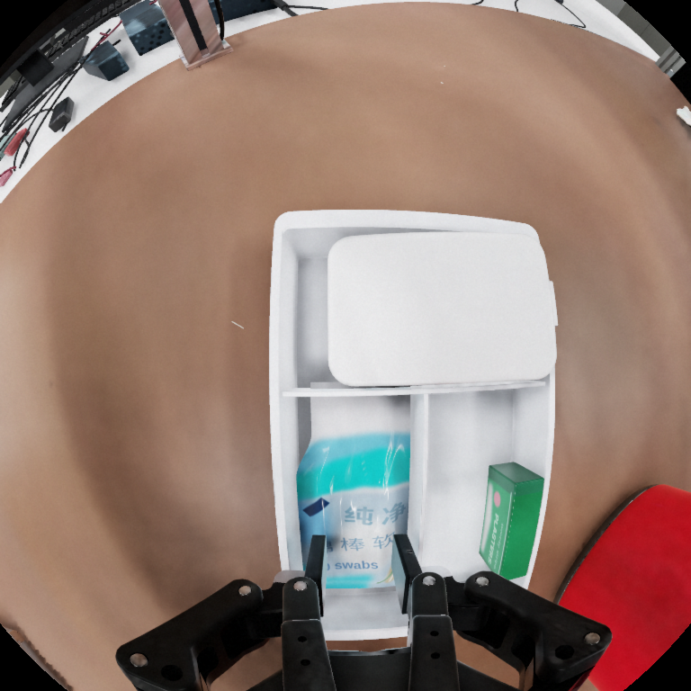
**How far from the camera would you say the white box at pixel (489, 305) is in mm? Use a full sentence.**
The distance from the camera to the white box at pixel (489, 305) comes out to 129 millimetres.

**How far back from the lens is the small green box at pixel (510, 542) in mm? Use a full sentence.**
The small green box at pixel (510, 542) lies at roughly 121 millimetres from the camera.

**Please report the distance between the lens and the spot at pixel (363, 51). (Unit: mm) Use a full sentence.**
From the lens, the spot at pixel (363, 51) is about 194 millimetres away.

